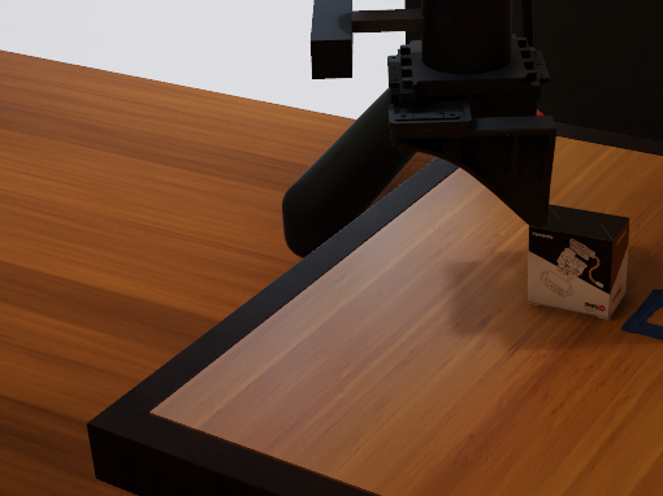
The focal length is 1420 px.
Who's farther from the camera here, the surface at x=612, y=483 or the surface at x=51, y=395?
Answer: surface at x=51, y=395
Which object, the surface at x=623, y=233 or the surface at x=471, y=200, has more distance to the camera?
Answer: surface at x=471, y=200
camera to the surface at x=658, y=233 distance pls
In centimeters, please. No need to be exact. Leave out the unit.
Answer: 108
